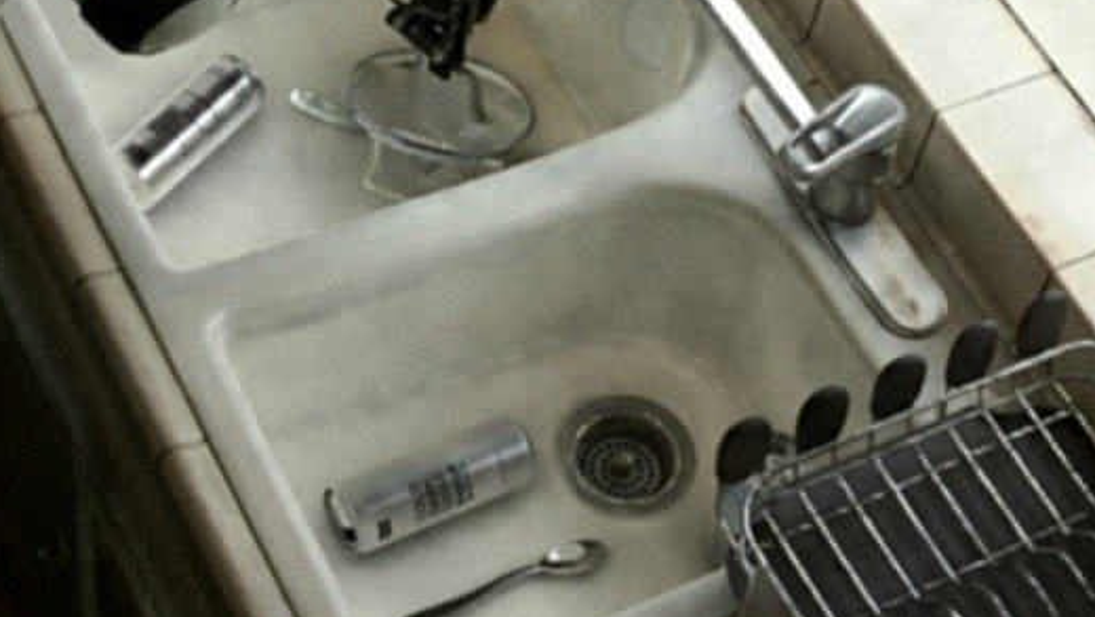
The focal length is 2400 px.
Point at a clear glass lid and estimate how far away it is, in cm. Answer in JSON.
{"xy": [449, 121], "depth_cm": 204.0}
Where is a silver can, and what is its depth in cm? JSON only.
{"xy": [508, 453], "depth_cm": 180.7}
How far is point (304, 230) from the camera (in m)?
2.023
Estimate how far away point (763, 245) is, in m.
1.804
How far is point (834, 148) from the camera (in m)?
1.732
